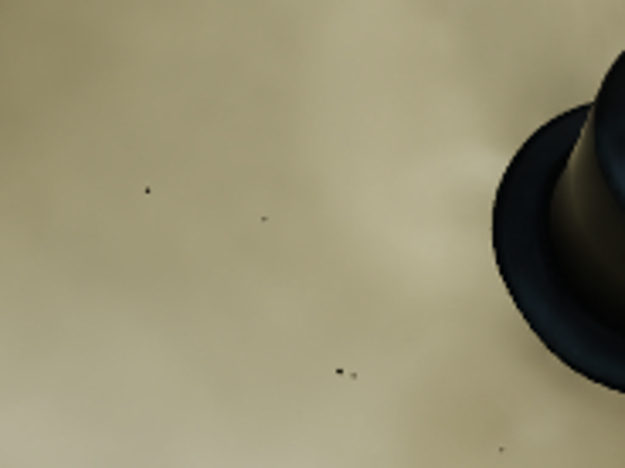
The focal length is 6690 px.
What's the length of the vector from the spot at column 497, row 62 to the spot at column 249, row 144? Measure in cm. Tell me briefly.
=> Estimated: 2.4 cm.
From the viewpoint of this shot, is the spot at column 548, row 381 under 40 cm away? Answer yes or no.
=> no
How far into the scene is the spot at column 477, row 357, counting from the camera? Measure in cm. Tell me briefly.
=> Depth: 56.6 cm.
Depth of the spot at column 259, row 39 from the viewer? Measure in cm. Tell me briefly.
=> Depth: 57.6 cm.
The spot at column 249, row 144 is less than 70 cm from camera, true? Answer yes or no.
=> yes
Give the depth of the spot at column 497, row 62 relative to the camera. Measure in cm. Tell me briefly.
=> Somewhere near 57.9 cm.
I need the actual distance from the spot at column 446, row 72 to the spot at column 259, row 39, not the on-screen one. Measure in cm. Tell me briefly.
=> Estimated: 1.7 cm.
